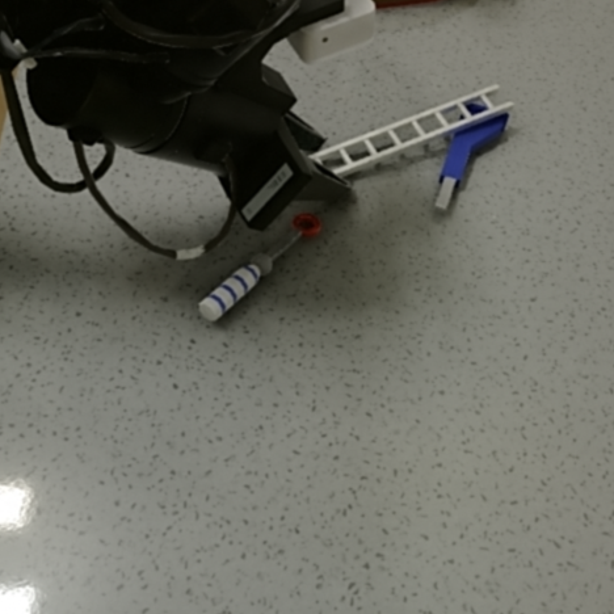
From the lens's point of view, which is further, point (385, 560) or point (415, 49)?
point (415, 49)

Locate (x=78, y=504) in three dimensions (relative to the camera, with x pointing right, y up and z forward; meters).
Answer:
(-0.111, -0.096, 0.367)

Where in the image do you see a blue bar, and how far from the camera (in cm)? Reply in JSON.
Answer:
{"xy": [457, 154], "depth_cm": 51.9}

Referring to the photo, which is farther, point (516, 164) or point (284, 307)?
point (516, 164)

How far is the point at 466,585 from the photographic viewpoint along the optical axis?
35.2cm

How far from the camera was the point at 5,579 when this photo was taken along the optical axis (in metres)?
0.344

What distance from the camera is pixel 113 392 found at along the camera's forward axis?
0.405 meters

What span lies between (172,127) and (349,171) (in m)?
0.166

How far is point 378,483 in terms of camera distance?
15.01 inches

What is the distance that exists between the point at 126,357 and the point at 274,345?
3.23 inches

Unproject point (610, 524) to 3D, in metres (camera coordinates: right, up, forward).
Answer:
(0.155, -0.111, 0.374)

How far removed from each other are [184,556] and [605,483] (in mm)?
219

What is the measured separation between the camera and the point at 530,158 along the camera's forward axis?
0.537 meters

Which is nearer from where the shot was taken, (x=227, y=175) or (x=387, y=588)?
(x=387, y=588)

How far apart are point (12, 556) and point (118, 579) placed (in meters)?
0.051

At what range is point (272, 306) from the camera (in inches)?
17.52

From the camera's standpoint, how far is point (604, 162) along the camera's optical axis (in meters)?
0.539

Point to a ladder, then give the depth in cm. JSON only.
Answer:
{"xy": [381, 158], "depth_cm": 51.2}

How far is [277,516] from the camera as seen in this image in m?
0.368
